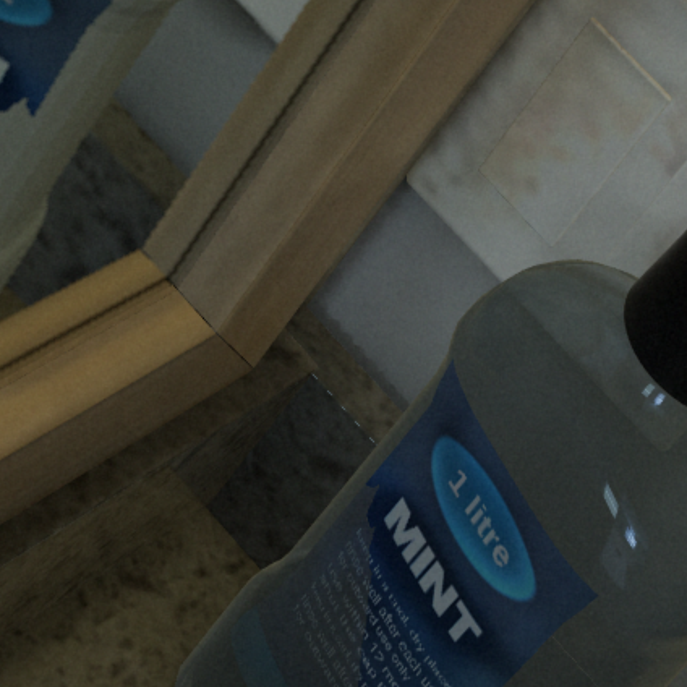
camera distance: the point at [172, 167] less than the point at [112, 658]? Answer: Yes
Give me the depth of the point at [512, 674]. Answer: About 0.691 metres
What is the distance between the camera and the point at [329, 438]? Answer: About 0.813 metres
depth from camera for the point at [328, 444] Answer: About 0.814 metres
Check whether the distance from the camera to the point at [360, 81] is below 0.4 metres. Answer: No
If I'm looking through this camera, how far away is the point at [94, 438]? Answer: About 0.709 metres
